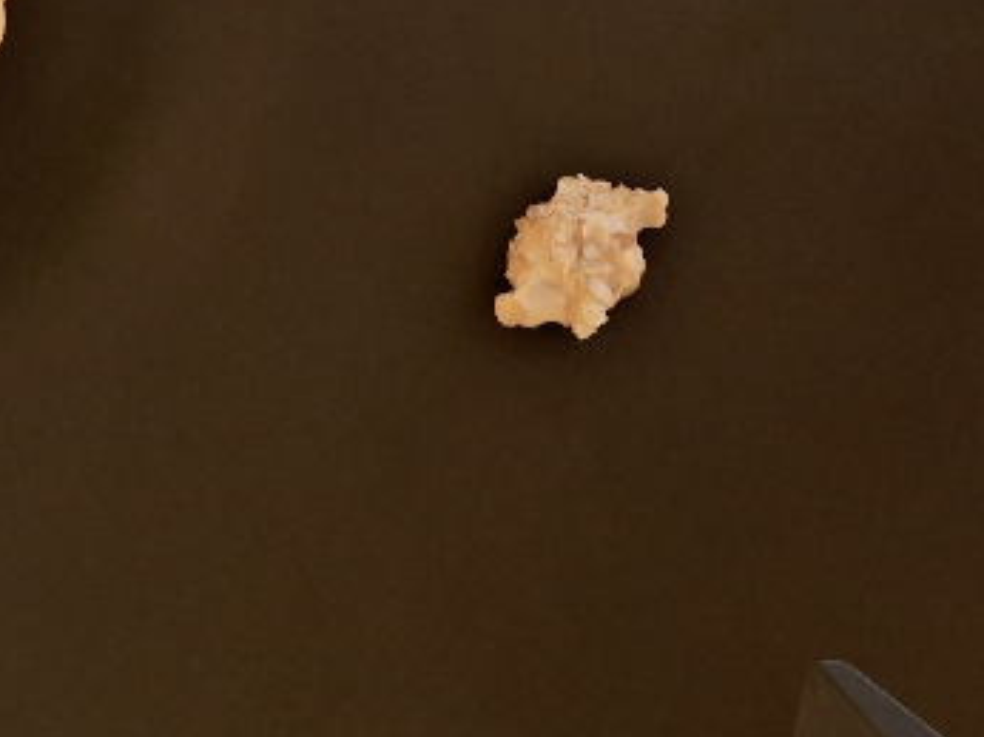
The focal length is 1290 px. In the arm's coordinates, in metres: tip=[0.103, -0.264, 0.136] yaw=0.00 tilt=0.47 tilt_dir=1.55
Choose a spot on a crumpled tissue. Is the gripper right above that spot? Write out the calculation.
Crumpled tissue: at (558, 240)
Spot straight below the gripper: (304, 421)
Error right in the picture ≈ 0.050 m
Error up in the picture ≈ 0.040 m
Picture right, in the arm's axes = (cos(yaw), sin(yaw)) = (cos(0.00), sin(0.00)) = (1.000, 0.000)
Picture up, in the arm's axes = (-sin(yaw), cos(yaw)) = (0.000, 1.000)
Move = error right × picture right + error up × picture up = 0.050 × (1.000, 0.000) + 0.040 × (0.000, 1.000) = (0.050, 0.040) m
Target = tip + move = (0.103, -0.264) + (0.050, 0.040) = (0.153, -0.224) m
Length of the move = √(0.050² + 0.040²) = 0.064 m
Lined up (within 0.02 m)? 0.064 ≥ 0.02, so no
